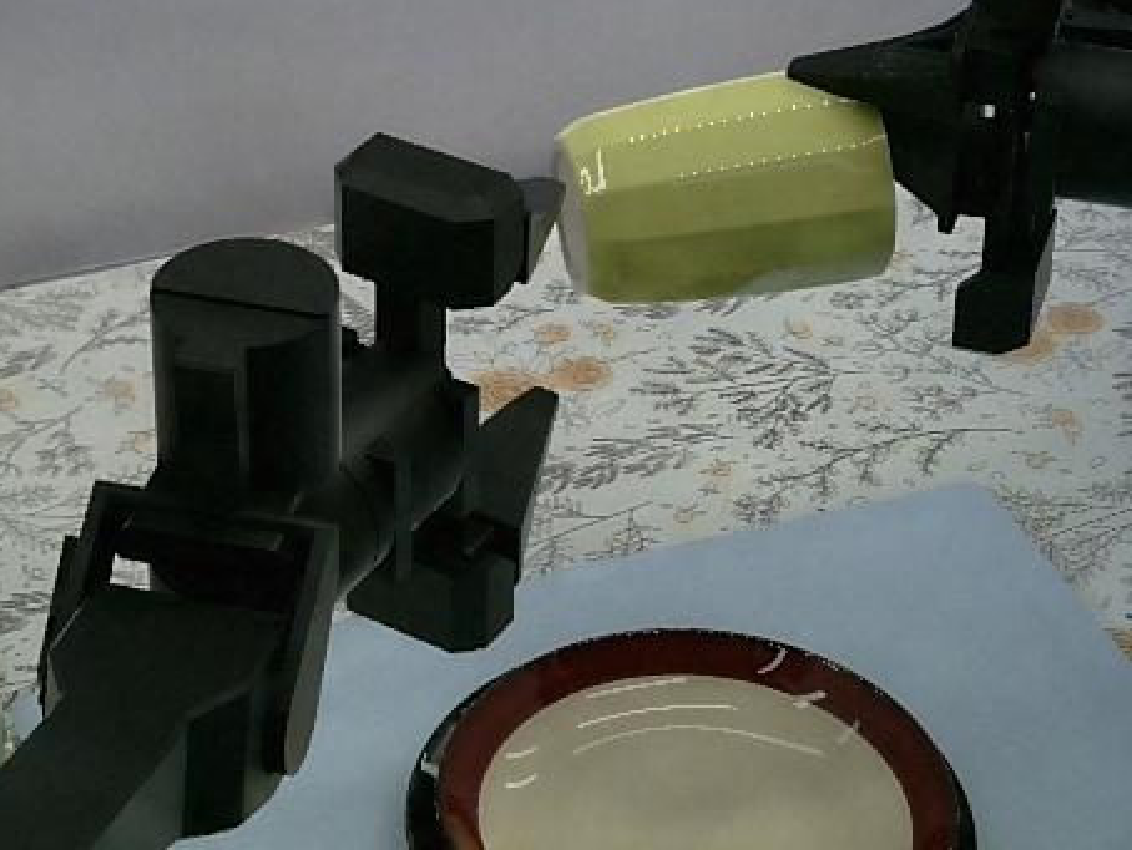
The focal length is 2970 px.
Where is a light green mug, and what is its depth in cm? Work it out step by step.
Pixel: (676, 200)
Edge pixels: (710, 85), (736, 296)
Span in the image = sqrt((736 - 710)**2 + (296 - 85)**2) = 213 px
Actual span ~ 8.0 cm
Distance from the camera = focal length * actual span / span in the image = 2970 * 8.0 / 213 = 111.5 cm
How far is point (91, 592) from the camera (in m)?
0.890
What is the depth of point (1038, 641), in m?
1.314
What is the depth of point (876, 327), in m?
1.528
